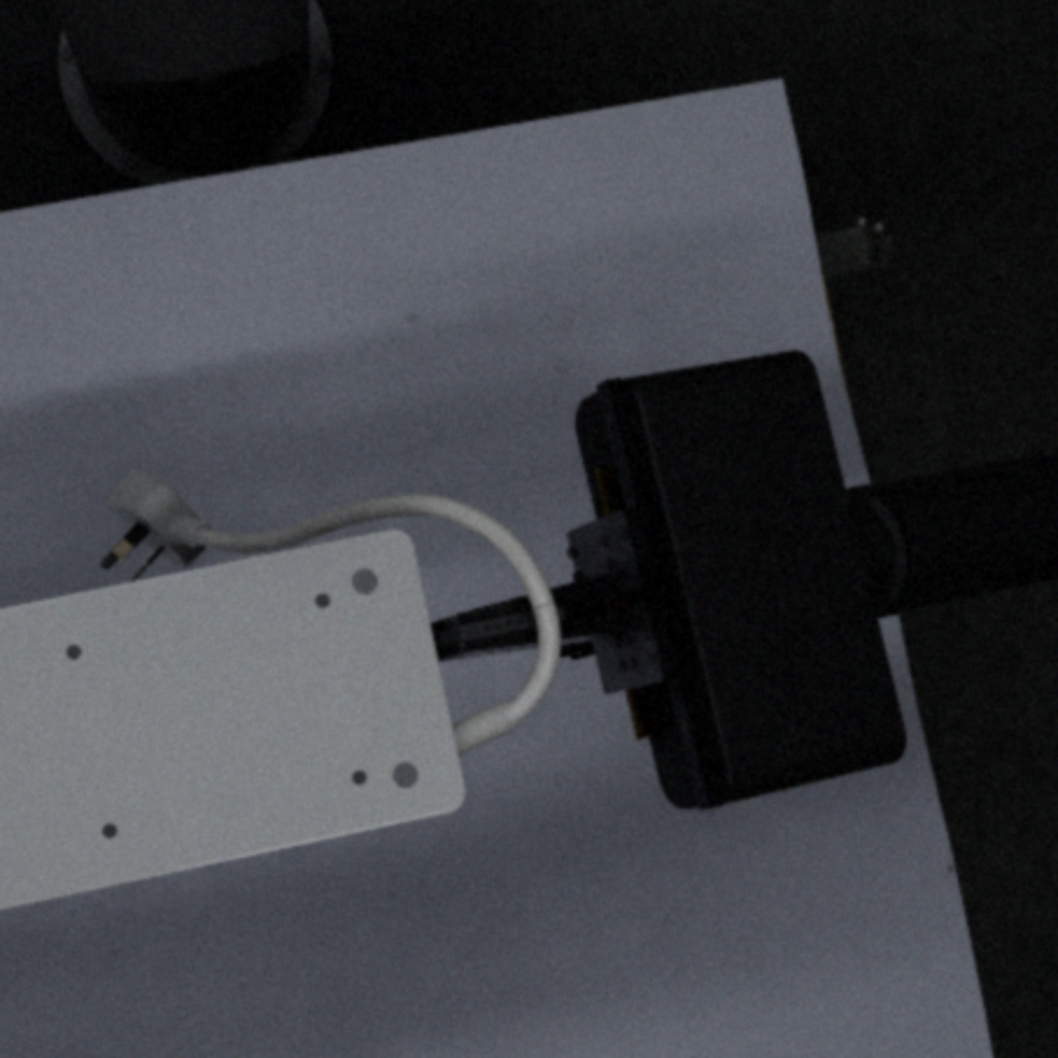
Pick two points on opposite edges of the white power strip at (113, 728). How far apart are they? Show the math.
True size ≈ 9.0 cm
Opposite edges: (86, 592), (144, 878)
Apparent size = √((144 - 86)² + (878 - 592)²) = 292 px
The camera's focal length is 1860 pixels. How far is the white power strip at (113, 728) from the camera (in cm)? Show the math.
Depth = focal length · true size / apparent size = 1860 · 9.0 / 292 = 57.3 cm
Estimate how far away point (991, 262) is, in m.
1.542
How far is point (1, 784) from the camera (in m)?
0.569
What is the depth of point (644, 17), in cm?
154.1
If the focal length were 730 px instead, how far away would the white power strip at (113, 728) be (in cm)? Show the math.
Depth = focal length · true size / apparent size = 730 · 9.0 / 292 = 22.5 cm
